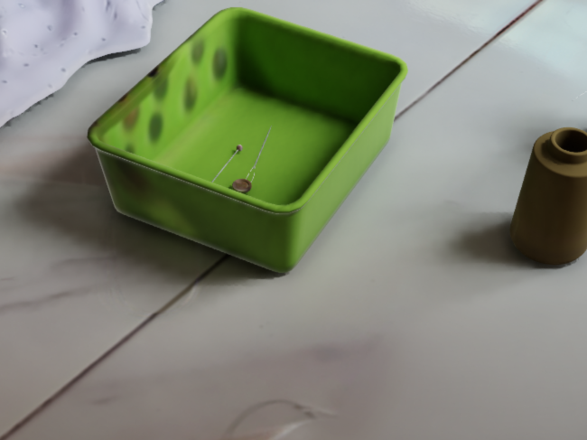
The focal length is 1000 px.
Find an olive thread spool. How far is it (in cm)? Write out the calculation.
Position in the image: (544, 216)
Endpoints: (542, 262), (576, 128)
Apparent size = √((576 − 542)² + (262 − 128)²) = 138 px
Real size ≈ 7.5 cm
Depth = focal length × real size ÷ apparent size = 1000 × 7.5 ÷ 138 = 54.3 cm
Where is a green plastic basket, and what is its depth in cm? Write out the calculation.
Position in the image: (204, 87)
Endpoints: (132, 87), (363, 174)
Apparent size = √((363 − 132)² + (174 − 87)²) = 247 px
Real size ≈ 13.3 cm
Depth = focal length × real size ÷ apparent size = 1000 × 13.3 ÷ 247 = 53.8 cm
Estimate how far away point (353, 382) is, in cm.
48.2
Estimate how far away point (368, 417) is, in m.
0.468
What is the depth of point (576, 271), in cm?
54.7
